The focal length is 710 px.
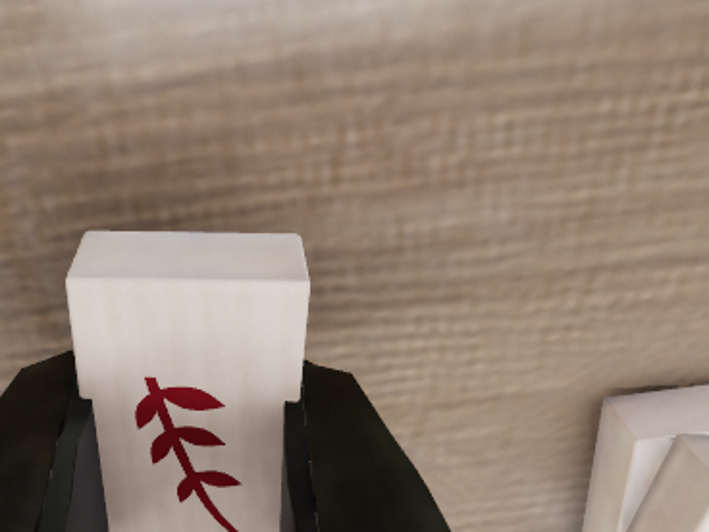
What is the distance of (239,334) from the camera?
0.084 metres

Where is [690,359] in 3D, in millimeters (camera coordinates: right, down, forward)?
(68, 21, 162)

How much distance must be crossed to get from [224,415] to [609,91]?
0.086m

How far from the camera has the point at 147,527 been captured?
0.318 ft

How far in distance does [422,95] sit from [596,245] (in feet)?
0.151

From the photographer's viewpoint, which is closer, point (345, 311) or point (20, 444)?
point (20, 444)

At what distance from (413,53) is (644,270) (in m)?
0.064

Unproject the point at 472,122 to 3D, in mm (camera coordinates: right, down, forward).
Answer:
(19, -24, 130)

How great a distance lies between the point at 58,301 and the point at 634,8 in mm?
111

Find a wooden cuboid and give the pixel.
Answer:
[220, 371]

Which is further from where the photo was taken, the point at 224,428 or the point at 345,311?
the point at 345,311

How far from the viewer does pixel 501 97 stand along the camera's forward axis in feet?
0.422

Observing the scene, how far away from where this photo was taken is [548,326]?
15.2 cm

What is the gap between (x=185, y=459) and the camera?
92mm

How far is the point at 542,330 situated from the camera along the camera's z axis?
15.2cm

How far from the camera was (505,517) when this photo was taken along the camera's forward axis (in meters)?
0.177

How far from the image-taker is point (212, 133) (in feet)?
0.402
